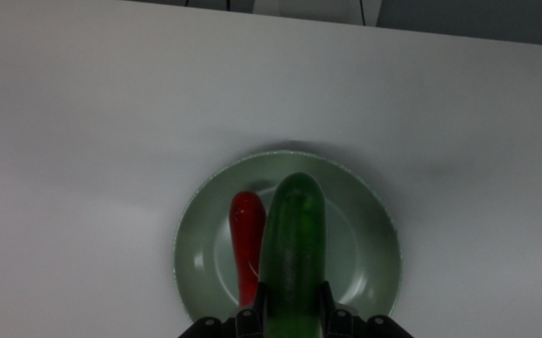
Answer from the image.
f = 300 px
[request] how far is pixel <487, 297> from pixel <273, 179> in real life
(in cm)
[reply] Approx. 22.5 cm
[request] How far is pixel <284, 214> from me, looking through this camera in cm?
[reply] Approx. 19.0 cm
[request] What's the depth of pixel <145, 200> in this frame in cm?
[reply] Approx. 29.3 cm
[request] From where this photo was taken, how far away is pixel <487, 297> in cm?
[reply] Approx. 26.3 cm
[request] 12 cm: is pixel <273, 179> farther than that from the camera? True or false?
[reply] True
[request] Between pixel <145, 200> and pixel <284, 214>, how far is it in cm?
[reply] Approx. 16.4 cm
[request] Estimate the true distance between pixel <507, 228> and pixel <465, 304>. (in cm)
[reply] Approx. 8.0 cm
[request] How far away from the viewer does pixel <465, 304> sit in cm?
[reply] Approx. 26.6 cm
